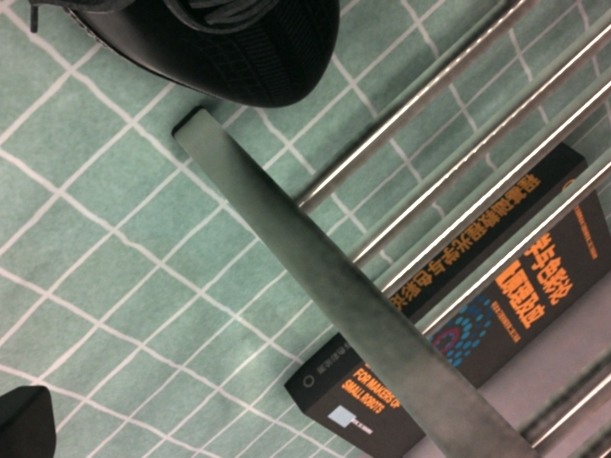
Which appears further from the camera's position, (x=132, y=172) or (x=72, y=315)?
(x=72, y=315)

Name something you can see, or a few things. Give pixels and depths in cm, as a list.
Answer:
- metal shoe rack [203, 137]: 34.0 cm

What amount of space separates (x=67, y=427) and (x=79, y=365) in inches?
2.00

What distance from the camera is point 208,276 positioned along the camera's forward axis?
42.8cm

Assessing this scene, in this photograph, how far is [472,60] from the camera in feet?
1.08

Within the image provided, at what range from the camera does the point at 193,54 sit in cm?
28.4

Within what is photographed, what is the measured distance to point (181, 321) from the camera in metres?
0.44

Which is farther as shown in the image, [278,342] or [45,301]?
[278,342]

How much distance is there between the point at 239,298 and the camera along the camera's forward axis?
0.45 m

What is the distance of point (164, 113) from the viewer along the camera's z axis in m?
0.35

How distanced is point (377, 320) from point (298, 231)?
5.3 cm

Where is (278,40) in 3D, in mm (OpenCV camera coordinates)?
(-11, -74, 293)

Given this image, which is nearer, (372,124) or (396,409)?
(372,124)

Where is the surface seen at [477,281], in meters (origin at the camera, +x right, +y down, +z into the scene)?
(0.101, 0.031, 0.445)

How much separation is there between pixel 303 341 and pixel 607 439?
0.26m

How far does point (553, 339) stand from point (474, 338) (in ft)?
0.31

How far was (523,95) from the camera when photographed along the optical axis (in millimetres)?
369

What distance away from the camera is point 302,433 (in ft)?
1.92
